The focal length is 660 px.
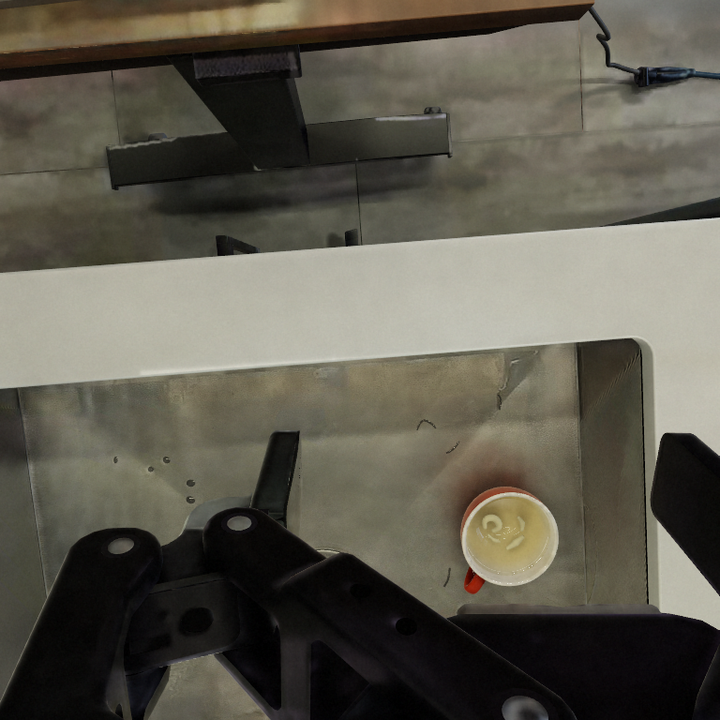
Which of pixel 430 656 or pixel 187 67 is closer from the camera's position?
pixel 430 656

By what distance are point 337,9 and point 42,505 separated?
541 mm

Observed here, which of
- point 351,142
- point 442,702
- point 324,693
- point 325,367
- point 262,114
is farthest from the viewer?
point 351,142

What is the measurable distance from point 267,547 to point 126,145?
1.18m

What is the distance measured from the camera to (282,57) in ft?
1.76

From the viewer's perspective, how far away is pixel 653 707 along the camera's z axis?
0.262 feet

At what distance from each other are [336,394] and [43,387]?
0.956ft

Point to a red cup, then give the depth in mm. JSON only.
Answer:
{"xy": [528, 546], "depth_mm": 643}

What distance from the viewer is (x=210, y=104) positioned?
2.283ft

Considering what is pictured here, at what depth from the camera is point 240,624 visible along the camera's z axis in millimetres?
112

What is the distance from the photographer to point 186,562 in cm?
11.1

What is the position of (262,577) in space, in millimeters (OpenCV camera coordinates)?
(-15, 32, 99)

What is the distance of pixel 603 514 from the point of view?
24.92 inches

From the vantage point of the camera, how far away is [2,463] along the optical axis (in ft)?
2.03

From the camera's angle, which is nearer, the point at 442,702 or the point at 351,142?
the point at 442,702

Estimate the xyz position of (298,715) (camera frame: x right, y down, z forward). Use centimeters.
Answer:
(-0.9, 5.2, 9.7)

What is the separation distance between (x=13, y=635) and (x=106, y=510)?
0.442 feet

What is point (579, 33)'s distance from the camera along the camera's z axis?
1.30 meters
